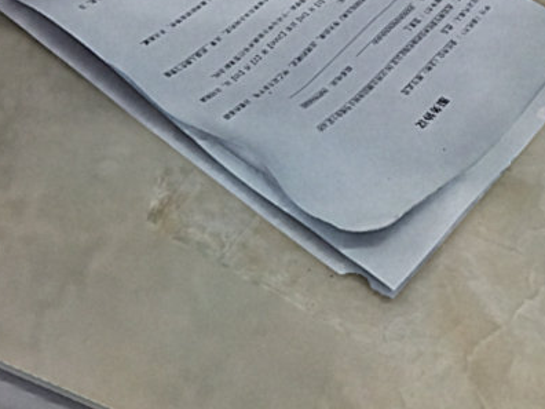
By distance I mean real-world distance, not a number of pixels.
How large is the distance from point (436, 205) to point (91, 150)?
18.8cm

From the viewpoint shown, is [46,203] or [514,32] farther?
[514,32]

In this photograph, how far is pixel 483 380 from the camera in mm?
362

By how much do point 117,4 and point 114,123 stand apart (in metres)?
0.080

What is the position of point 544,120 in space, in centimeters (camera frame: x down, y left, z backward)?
(-4.6, -15.0, -43.8)

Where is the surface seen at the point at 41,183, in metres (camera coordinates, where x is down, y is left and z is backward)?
(-0.011, 0.124, -0.405)

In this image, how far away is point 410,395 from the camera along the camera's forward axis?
35.6 cm

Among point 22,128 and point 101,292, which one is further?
point 22,128

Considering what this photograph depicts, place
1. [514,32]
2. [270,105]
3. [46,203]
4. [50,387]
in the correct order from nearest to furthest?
[50,387], [46,203], [270,105], [514,32]

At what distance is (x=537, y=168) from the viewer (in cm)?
42.3

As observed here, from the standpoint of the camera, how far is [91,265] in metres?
0.382

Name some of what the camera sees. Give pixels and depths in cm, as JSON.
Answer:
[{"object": "paper sheet", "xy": [424, 225], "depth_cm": 39.6}]

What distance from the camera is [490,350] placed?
0.369 m

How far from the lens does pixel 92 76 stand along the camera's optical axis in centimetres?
43.9

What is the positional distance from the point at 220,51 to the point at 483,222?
176 millimetres

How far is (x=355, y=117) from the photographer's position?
1.411ft

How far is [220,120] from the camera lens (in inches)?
16.42

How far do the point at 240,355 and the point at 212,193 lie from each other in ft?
0.299
